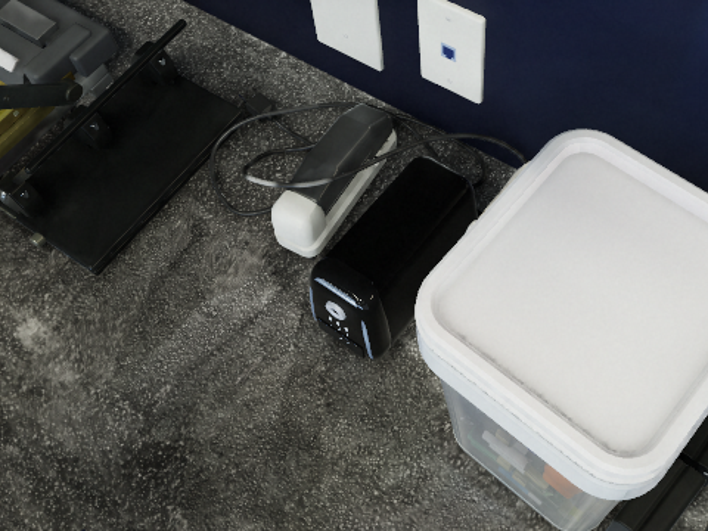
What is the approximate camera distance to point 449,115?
0.932 metres

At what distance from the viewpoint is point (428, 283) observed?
58.9cm

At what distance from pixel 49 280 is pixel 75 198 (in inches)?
3.56

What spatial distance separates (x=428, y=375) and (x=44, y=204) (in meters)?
0.425

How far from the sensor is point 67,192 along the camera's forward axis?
37.22 inches

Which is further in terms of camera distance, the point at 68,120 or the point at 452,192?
the point at 68,120

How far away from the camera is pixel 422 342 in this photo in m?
0.599

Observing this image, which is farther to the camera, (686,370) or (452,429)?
(452,429)

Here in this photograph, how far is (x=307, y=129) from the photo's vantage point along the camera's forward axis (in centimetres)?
97.7

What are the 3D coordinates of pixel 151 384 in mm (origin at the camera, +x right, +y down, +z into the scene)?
(-190, 111, 850)

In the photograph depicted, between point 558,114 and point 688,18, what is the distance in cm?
18.7

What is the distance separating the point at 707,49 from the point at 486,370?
0.298m

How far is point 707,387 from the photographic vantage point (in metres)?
0.538

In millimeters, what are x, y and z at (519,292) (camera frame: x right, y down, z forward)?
(108, 18, 591)

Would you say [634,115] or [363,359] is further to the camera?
[363,359]

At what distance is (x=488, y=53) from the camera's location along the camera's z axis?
0.814 meters

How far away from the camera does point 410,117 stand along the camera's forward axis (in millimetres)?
964

